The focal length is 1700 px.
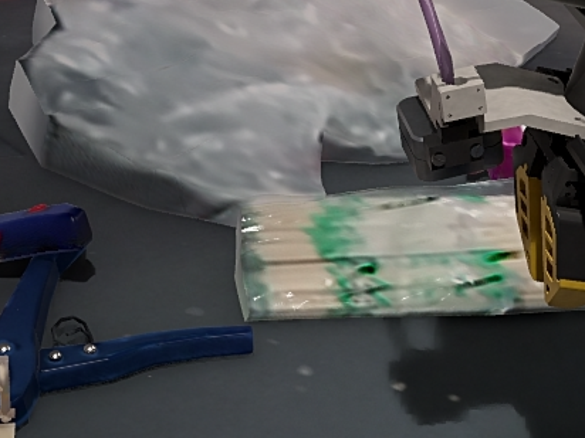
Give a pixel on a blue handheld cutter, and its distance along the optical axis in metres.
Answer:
[33,305], 1.006 metres

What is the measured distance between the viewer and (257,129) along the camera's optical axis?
1145 millimetres

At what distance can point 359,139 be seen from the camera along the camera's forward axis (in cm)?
118.4

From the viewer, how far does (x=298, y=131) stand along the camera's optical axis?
3.787ft

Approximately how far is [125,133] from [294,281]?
17.5 centimetres

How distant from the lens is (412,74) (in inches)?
48.99

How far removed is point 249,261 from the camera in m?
1.050

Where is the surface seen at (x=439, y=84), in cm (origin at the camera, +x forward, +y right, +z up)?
(72.9, 6.3, 5.8)

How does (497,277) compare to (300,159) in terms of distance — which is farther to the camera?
(300,159)

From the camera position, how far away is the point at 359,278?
3.418 ft

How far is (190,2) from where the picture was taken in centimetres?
129.5

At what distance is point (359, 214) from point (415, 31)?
0.843 ft

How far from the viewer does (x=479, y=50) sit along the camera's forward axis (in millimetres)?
1297

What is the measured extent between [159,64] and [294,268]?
240 millimetres

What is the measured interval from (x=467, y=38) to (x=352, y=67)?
0.120 m

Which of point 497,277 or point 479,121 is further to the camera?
point 497,277

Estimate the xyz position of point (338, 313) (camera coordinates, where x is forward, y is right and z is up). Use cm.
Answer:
(102.8, 2.8, -5.8)
